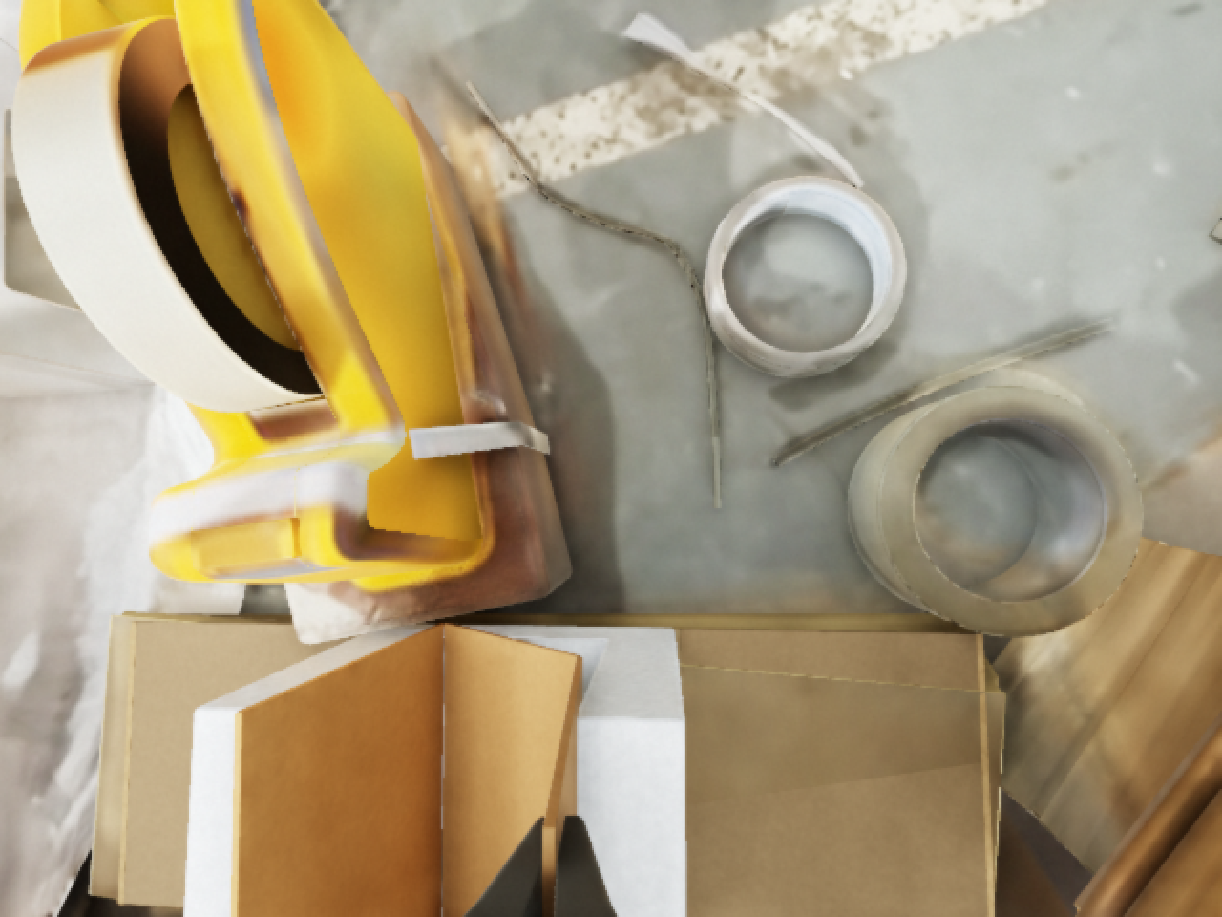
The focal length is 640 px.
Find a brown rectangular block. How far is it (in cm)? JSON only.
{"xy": [518, 545], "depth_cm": 26.3}
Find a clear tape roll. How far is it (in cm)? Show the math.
Position in the image: (835, 197)
Endpoints: (728, 349), (875, 202)
Span in the image = sqrt((875 - 728)^2 + (349 - 202)^2) = 208 px
True span: about 9.3 cm
Distance = focal length * true span / span in the image = 640 * 9.3 / 208 = 28.6 cm
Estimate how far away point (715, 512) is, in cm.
31.8
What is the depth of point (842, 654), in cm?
27.2
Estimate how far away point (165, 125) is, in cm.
15.4
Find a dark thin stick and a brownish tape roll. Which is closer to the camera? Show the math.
Dark thin stick: at (1070, 339), depth: about 30.4 cm
Brownish tape roll: at (1056, 595), depth: about 25.6 cm
Comparison: 25.6 < 30.4
Answer: brownish tape roll
